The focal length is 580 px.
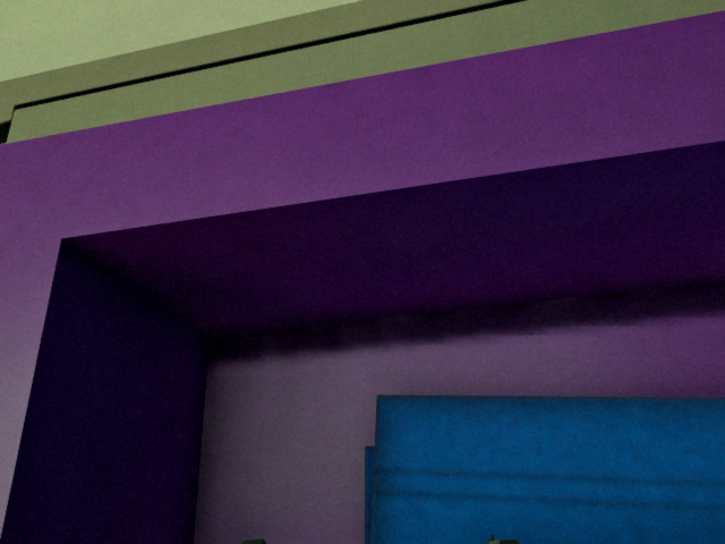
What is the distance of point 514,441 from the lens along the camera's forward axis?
4.25 inches

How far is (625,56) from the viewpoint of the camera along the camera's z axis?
0.084 m

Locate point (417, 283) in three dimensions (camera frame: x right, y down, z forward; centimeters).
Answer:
(1.1, 0.2, 11.5)

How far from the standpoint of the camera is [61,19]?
0.214 meters

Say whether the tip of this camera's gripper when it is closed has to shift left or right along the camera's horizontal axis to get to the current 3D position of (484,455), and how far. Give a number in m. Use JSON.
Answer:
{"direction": "right", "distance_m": 0.020}

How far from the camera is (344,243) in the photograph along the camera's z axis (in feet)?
0.322

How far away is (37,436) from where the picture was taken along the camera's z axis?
84mm

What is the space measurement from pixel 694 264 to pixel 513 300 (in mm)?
35

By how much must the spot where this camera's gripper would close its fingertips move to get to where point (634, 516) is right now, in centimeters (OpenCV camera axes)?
(4.4, -0.6, 1.0)

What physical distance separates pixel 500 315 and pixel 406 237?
41mm

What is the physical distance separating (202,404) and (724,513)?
4.09 inches

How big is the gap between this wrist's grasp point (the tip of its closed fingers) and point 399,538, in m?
0.018

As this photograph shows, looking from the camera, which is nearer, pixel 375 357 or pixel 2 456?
pixel 2 456

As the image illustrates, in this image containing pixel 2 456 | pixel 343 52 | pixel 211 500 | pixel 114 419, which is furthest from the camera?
pixel 343 52

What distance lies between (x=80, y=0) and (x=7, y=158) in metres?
0.145

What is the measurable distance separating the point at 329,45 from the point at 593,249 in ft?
0.364

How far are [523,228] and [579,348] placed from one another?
0.039 metres

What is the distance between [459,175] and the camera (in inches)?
3.23

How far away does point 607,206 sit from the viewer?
0.090 m

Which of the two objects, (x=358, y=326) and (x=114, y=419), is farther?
(x=358, y=326)

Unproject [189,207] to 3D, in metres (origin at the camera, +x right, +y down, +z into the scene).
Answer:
(-0.027, -0.010, 0.090)

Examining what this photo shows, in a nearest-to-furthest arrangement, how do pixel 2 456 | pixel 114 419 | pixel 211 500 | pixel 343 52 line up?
1. pixel 2 456
2. pixel 114 419
3. pixel 211 500
4. pixel 343 52

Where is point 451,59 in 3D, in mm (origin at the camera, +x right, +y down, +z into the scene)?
(25, -60, 165)

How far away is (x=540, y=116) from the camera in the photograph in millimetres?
83

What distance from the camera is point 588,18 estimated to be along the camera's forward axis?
0.160 metres

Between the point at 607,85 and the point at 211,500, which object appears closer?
the point at 607,85
